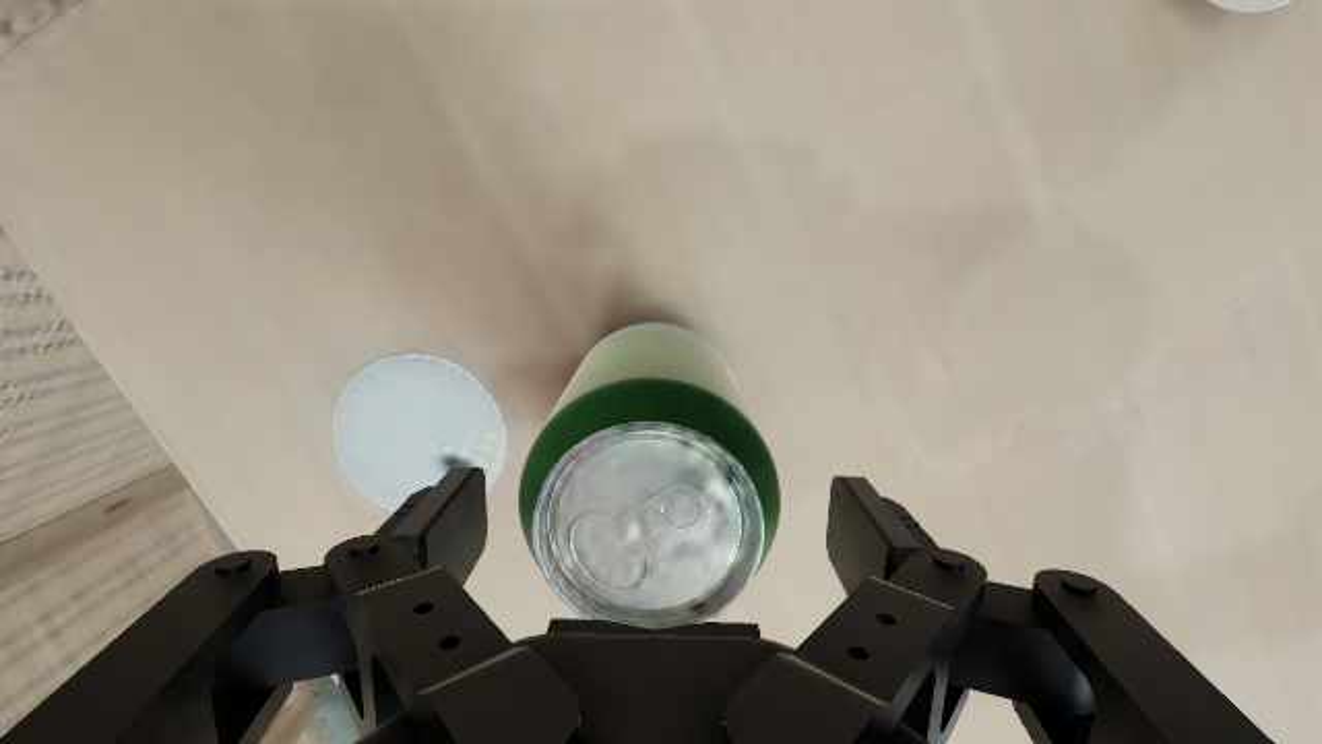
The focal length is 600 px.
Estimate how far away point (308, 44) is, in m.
0.22
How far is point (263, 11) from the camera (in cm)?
21.4
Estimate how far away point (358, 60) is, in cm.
21.8
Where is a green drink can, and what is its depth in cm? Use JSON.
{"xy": [672, 426], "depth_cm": 13.1}
